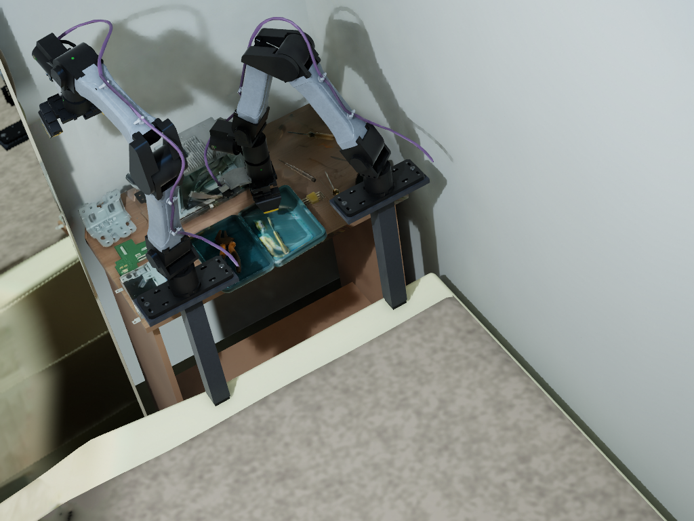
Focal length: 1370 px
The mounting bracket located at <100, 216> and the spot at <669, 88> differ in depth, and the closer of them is the spot at <669, 88>.
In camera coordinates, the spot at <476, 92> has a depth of 275 cm.
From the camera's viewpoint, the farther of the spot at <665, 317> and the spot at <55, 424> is the spot at <55, 424>.
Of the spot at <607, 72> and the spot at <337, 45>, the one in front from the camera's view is the spot at <607, 72>.
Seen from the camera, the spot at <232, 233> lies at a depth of 323 cm.
